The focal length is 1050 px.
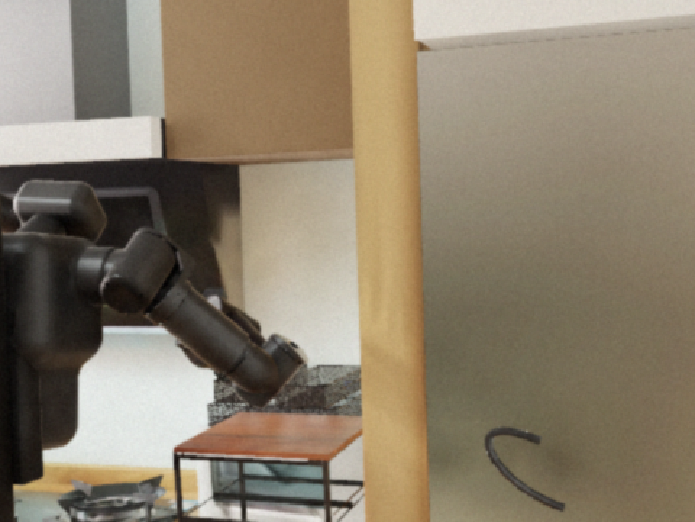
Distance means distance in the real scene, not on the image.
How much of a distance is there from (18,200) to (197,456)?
0.565 meters

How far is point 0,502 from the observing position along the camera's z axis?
65.38 inches

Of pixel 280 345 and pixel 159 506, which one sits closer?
pixel 280 345

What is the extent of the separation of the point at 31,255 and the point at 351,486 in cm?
85.2

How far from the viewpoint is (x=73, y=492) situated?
2424 millimetres

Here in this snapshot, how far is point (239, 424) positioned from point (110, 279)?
19.75 inches

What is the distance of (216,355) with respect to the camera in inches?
70.12

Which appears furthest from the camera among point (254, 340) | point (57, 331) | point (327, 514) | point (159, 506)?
point (159, 506)

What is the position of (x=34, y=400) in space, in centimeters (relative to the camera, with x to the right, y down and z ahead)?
(-51.6, 23.0, 171.1)

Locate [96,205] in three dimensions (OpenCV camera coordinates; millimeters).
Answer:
(-458, -102, 1900)

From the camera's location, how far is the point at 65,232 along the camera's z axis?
74.77 inches

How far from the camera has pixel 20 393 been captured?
1.682m

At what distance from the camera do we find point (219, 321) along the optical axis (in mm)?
1782

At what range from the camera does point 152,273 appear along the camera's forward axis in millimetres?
1735

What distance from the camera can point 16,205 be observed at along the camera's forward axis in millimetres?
1884

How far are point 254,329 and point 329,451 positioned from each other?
1.015ft

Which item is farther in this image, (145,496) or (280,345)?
(145,496)
